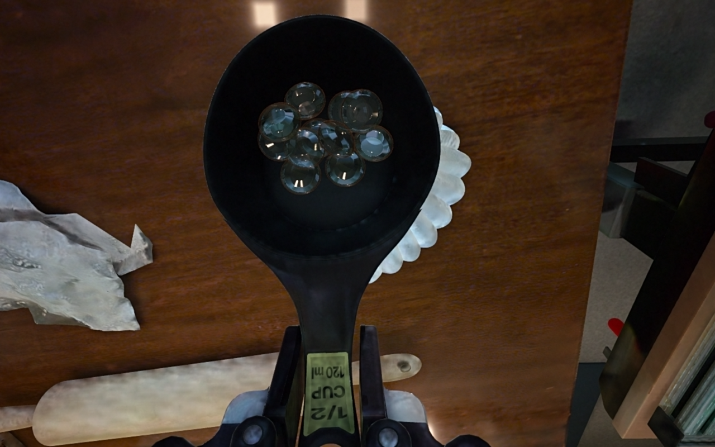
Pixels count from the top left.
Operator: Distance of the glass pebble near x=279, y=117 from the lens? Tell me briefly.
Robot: Looks like 13.6 centimeters.
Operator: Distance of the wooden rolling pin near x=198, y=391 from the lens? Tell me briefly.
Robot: Looks like 30.7 centimeters.
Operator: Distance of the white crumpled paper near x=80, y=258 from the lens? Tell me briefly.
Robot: Looks like 26.5 centimeters.
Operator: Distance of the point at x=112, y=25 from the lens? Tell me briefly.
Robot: Looks like 21.9 centimeters.
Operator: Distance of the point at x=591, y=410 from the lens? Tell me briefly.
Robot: Looks like 156.5 centimeters.
